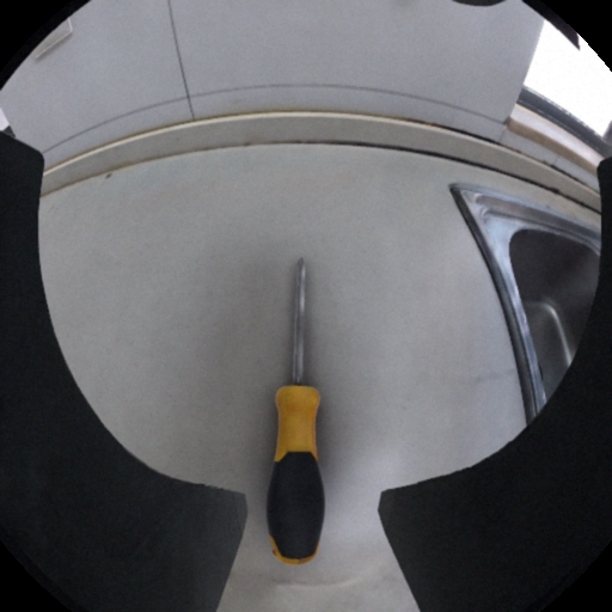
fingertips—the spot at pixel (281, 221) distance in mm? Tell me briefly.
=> 214 millimetres away.
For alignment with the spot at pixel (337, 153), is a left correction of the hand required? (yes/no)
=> no
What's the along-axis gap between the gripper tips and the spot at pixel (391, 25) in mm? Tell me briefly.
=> 82 millimetres ahead.
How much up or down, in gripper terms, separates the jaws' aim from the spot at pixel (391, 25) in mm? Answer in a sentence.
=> Move 384 millimetres up.
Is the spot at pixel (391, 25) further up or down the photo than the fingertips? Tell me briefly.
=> In the photo, the spot at pixel (391, 25) appears further up.
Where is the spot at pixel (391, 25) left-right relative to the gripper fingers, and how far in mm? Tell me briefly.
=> Around 93 millimetres right.
